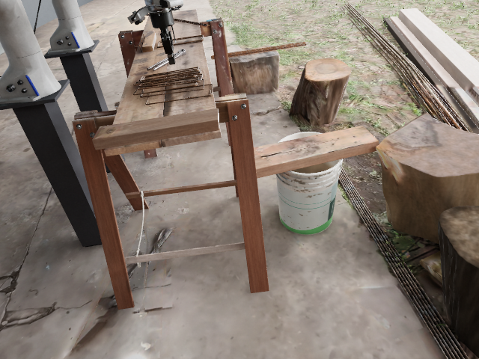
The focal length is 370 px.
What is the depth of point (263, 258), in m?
1.418
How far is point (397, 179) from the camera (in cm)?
145.4
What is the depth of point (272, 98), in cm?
290.9
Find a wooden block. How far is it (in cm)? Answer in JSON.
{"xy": [150, 38], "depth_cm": 176.2}
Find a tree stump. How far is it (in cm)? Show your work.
Position in the image: (314, 83)
Edges: (308, 125), (331, 58)
Apparent size = sqrt((331 - 308)**2 + (125 - 58)**2) = 71 px
Physical size ~ 47.2 cm
Distance from the camera = focal length * physical size / apparent size = 370 * 47.2 / 71 = 246.0 cm
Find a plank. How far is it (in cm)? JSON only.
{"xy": [287, 160], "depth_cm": 144.1}
